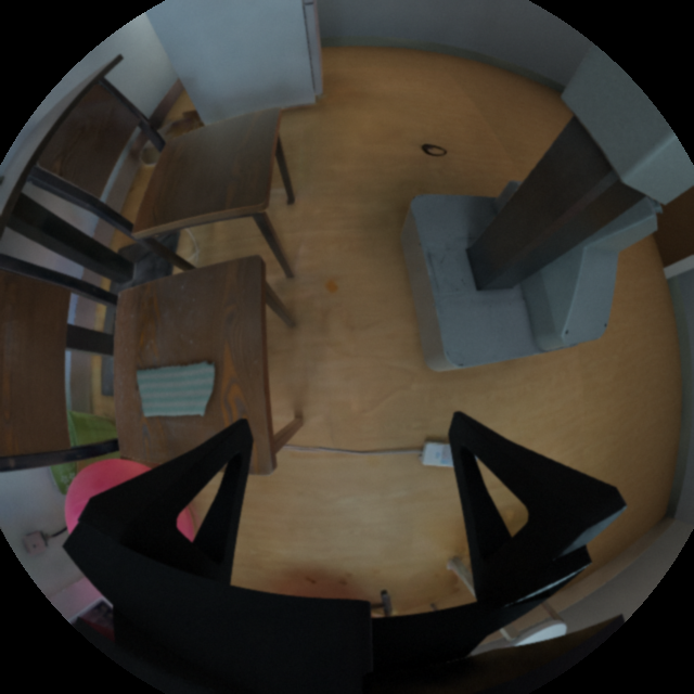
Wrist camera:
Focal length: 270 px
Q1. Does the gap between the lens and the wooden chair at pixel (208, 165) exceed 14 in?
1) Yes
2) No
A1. 1)

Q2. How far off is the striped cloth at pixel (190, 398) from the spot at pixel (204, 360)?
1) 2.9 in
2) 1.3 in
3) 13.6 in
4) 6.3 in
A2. 1)

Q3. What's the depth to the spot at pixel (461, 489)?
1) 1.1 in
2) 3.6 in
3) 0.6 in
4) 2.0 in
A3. 2)

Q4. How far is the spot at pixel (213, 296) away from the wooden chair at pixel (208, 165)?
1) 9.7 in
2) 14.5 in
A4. 2)

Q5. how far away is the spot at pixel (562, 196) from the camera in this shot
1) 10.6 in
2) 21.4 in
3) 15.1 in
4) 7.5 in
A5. 1)

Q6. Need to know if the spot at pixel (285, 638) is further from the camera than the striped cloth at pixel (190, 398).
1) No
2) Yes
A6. 1)

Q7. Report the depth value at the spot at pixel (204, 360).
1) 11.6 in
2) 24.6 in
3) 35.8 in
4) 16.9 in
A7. 4)

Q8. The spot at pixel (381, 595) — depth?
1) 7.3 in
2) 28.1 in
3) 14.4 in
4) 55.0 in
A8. 2)

